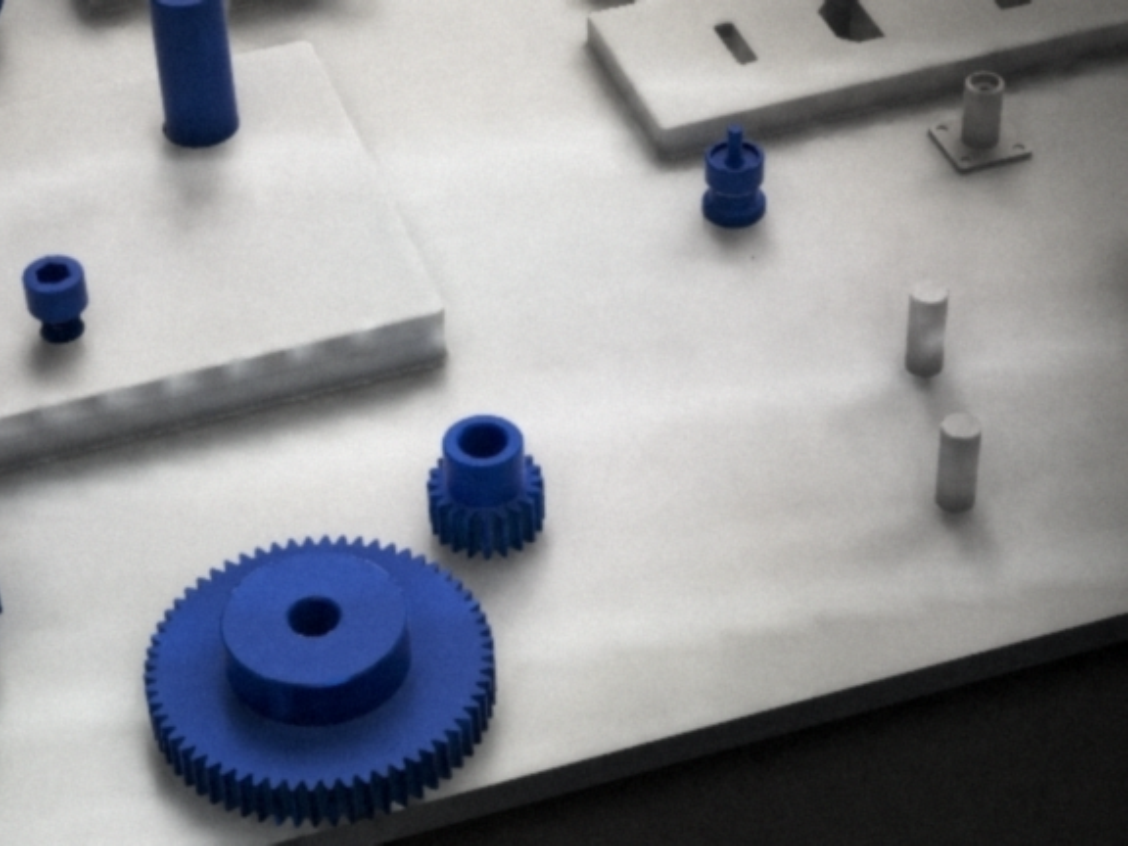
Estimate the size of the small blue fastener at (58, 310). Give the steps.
True size ≈ 1.8 cm
Opposite edges: (49, 256), (64, 342)
Size in the image = √((64 − 49)² + (342 − 256)²) = 87 px
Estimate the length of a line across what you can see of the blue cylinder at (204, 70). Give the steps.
True size ≈ 1.6 cm
Opposite edges: (158, 76), (232, 67)
Size in the image = √((232 − 158)² + (76 − 67)²) = 75 px
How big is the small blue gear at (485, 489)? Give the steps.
True size ≈ 2.7 cm
Opposite edges: (485, 415), (485, 559)
Size in the image = 559 − 415 = 144 px
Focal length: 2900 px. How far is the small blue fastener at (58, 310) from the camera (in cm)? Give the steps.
Depth = focal length × true size ÷ size in the image = 2900 × 1.8 ÷ 87 = 60.0 cm
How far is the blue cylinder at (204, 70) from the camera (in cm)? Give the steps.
Depth = focal length × true size ÷ size in the image = 2900 × 1.6 ÷ 75 = 61.9 cm
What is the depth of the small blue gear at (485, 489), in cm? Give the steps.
Depth = focal length × true size ÷ size in the image = 2900 × 2.7 ÷ 144 = 54.4 cm
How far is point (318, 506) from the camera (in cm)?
56.2
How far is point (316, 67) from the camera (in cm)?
65.1
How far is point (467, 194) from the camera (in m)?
0.634
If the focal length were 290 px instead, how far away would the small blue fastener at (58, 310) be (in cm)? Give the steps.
Depth = focal length × true size ÷ size in the image = 290 × 1.8 ÷ 87 = 6.0 cm
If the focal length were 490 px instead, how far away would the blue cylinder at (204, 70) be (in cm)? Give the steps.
Depth = focal length × true size ÷ size in the image = 490 × 1.6 ÷ 75 = 10.5 cm
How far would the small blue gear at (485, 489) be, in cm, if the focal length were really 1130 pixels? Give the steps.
Depth = focal length × true size ÷ size in the image = 1130 × 2.7 ÷ 144 = 21.2 cm
